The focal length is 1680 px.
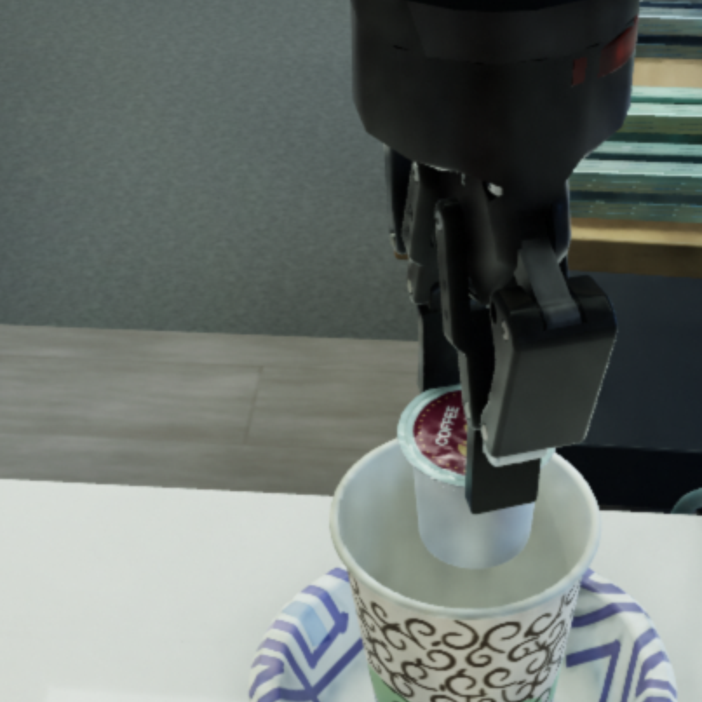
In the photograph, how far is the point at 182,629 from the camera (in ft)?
2.195

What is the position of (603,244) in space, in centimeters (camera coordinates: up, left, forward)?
(6.8, -16.2, 108.5)

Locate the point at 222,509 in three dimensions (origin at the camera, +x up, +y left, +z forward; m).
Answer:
(-0.068, 0.055, 0.722)

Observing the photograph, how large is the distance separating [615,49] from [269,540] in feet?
1.111

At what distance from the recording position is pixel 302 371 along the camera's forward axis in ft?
7.054

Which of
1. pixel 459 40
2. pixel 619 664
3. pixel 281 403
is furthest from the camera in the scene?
pixel 281 403

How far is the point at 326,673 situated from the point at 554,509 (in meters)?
0.117

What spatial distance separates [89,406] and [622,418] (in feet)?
2.276

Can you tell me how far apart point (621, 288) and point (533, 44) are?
1577 millimetres

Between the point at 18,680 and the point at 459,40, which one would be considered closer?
the point at 459,40

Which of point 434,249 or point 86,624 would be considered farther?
point 86,624

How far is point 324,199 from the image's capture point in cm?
245.9

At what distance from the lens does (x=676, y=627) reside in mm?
663

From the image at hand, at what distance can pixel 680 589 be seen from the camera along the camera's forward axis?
0.678 metres

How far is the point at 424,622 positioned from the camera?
0.530 m

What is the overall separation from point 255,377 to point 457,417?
161.2cm

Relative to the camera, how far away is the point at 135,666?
0.655m

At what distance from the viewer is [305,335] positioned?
7.254ft

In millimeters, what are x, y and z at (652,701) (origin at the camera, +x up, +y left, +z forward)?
(-122, -105, 587)

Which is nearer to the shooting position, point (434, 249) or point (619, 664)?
point (434, 249)

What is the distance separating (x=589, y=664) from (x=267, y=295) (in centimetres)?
167.3

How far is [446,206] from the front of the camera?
0.460 m

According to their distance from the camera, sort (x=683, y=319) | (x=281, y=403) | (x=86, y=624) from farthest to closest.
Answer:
(x=281, y=403) → (x=683, y=319) → (x=86, y=624)
